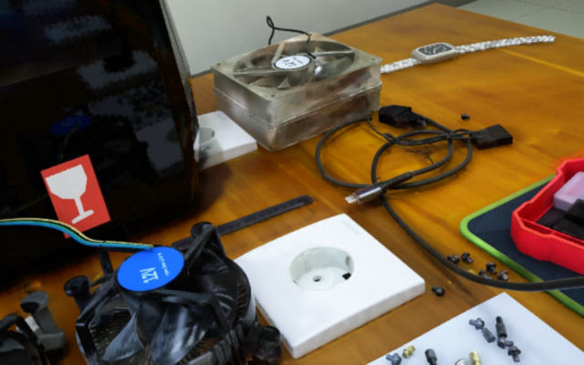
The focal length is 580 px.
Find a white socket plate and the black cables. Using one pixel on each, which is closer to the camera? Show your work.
White socket plate: pixel (328, 299), depth: about 31.4 cm
Black cables: pixel (408, 121), depth: about 48.5 cm
Depths: 31.4 < 48.5
Closer: white socket plate
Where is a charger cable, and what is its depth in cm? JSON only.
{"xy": [574, 283], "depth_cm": 21.9}
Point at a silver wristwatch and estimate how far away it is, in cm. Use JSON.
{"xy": [426, 51], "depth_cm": 61.5}
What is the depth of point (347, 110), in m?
0.511
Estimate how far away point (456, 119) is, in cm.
49.5
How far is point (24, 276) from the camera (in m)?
0.393
